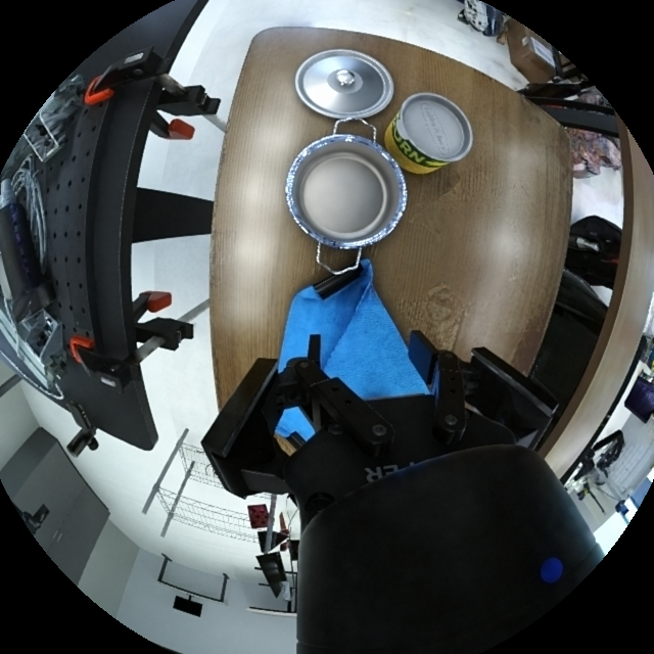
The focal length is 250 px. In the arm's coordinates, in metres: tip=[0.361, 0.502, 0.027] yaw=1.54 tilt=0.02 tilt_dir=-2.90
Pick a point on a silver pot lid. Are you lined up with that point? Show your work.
Silver pot lid: at (368, 93)
Spot straight below the gripper: (351, 307)
Gap right in the image ≈ 0.021 m
Gap up in the image ≈ 0.224 m
Image right, in the arm's axes = (cos(yaw), sin(yaw)) = (cos(1.54), sin(1.54)) = (0.031, 1.000)
Image up, in the arm's axes = (-sin(yaw), cos(yaw)) = (-1.000, 0.031)
Move = gap right × image right + gap up × image up = 0.021 × (0.031, 1.000) + 0.224 × (-1.000, 0.031) = (-0.223, 0.028) m
New position = tip + move = (0.361, 0.502) + (-0.223, 0.028) = (0.138, 0.530) m
Length of the move = √((-0.223)² + 0.028²) = 0.225 m
Lined up (within 0.02 m)? 0.225 ≥ 0.02, so no
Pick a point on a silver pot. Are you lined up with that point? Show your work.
Silver pot: at (324, 184)
Spot straight below the gripper: (351, 307)
Gap right in the image ≈ -0.025 m
Gap up in the image ≈ 0.119 m
Image right, in the arm's axes = (cos(yaw), sin(yaw)) = (cos(1.54), sin(1.54)) = (0.031, 1.000)
Image up, in the arm's axes = (-sin(yaw), cos(yaw)) = (-1.000, 0.031)
Move = gap right × image right + gap up × image up = -0.025 × (0.031, 1.000) + 0.119 × (-1.000, 0.031) = (-0.120, -0.021) m
New position = tip + move = (0.361, 0.502) + (-0.120, -0.021) = (0.241, 0.481) m
Length of the move = √((-0.120)² + (-0.021)²) = 0.122 m
Lined up (within 0.02 m)? 0.122 ≥ 0.02, so no
